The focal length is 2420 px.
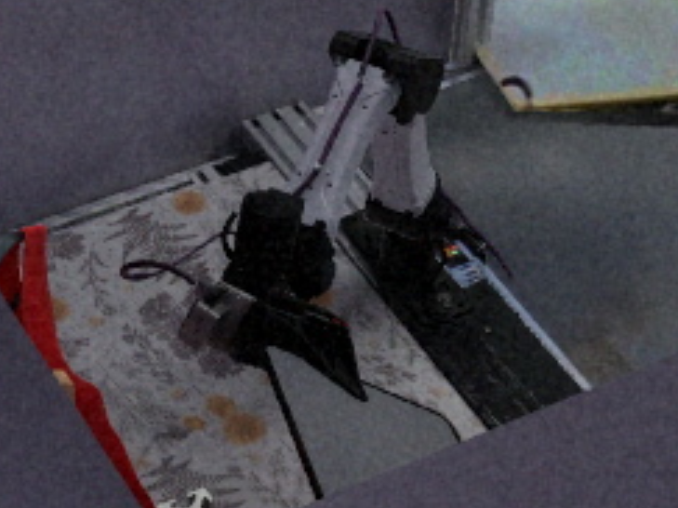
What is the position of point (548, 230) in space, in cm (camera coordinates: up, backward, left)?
(2.8, -289.3, -25.0)

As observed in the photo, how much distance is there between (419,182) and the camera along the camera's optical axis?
2.667 m

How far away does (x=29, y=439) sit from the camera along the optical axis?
59.08 inches

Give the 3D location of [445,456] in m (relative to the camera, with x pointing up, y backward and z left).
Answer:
(-0.116, -1.390, -0.061)

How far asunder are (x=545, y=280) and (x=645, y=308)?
0.121 metres

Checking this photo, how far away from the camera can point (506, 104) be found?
10.026ft

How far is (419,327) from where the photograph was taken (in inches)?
108.92

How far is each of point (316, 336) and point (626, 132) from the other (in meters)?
0.894

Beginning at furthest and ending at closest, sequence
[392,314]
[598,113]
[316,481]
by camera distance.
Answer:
[598,113] > [392,314] > [316,481]

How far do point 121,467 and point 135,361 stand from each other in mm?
408

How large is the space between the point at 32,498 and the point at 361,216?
137.3 cm

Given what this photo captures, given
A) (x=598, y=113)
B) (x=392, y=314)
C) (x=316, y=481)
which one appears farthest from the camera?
(x=598, y=113)

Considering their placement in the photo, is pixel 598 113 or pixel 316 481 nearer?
pixel 316 481

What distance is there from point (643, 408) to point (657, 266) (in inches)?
55.26

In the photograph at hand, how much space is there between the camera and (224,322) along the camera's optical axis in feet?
7.346

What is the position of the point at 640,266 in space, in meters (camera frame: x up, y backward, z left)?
(-0.015, -2.856, -0.355)

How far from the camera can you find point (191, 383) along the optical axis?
8.817 feet

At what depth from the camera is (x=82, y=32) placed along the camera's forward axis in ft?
9.093

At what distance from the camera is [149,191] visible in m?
2.931

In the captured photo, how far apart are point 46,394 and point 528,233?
1509 mm

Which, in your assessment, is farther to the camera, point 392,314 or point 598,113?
point 598,113

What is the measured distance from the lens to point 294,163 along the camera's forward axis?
2959mm
